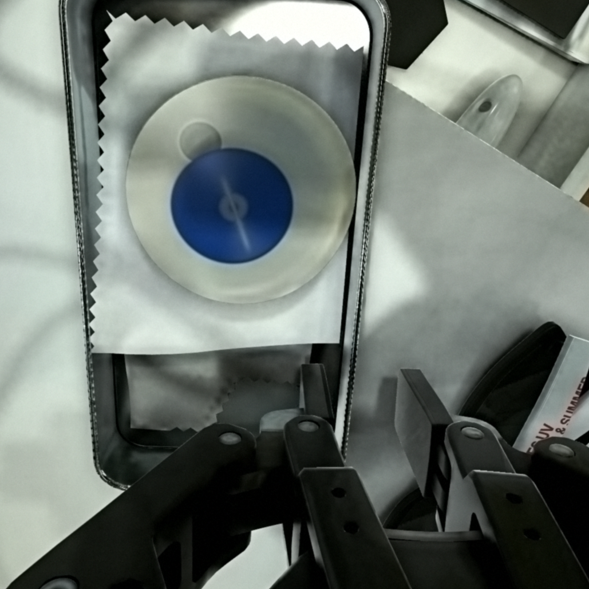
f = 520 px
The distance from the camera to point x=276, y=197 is 4.9 in.
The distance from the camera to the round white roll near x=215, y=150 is 4.7 in.
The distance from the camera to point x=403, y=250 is 6.7 in.
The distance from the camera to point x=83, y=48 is 5.2 in.
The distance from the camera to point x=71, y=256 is 6.6 in.
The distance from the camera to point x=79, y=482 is 7.8 in.
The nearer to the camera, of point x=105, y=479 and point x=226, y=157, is point x=226, y=157.
